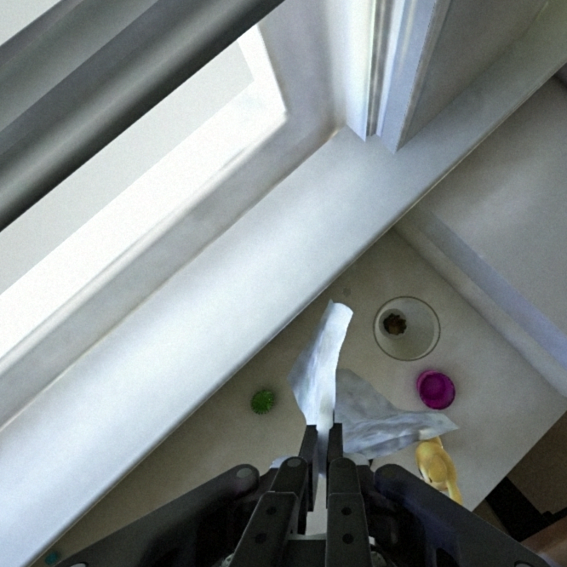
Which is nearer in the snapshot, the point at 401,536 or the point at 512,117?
the point at 401,536

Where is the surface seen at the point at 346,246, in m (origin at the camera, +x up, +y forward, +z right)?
(0.030, 0.187, 0.055)

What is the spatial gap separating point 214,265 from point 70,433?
15.9 centimetres

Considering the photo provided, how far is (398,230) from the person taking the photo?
0.42m

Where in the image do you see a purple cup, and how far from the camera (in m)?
(436,397), 0.394 m

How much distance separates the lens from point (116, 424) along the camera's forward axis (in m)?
0.23

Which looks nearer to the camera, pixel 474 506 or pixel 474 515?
pixel 474 515

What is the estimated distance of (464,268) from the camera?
0.26 metres

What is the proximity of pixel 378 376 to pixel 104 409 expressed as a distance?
0.37 metres

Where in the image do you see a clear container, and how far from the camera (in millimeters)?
(403, 344), 388 millimeters

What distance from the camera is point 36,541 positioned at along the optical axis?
23.8 cm

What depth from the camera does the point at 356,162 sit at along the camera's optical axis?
19.0 centimetres

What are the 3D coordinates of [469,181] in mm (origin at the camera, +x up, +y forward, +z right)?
(112, 223, 206)

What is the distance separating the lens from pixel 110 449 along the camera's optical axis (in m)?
0.23

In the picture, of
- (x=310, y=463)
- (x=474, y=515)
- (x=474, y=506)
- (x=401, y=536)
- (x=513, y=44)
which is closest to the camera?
(x=474, y=515)

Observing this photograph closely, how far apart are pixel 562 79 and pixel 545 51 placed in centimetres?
10.9

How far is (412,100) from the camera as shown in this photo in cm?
13.2

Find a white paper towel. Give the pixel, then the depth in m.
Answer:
[319, 386], 0.167 m

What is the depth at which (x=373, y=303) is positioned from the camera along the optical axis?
444 millimetres

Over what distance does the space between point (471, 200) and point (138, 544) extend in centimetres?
32.0
